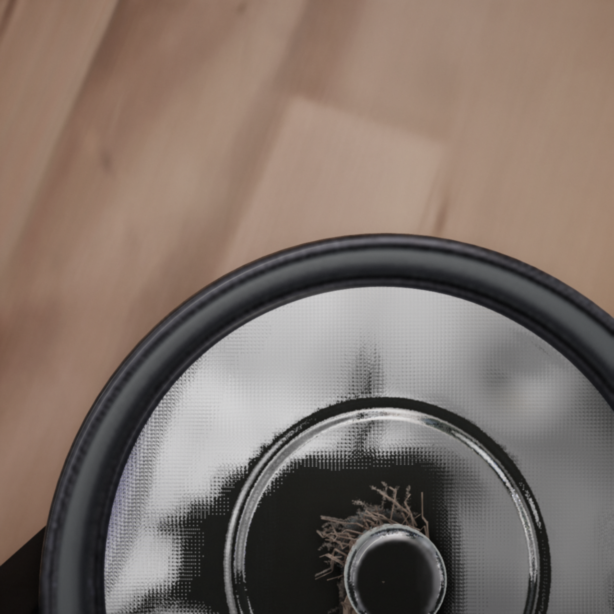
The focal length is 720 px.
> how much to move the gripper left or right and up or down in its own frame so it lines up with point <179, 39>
left 4.2 cm and up 5.7 cm
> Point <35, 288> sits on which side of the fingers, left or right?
left
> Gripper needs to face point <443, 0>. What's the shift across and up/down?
right 2.6 cm and up 6.6 cm
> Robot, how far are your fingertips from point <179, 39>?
13.2 cm
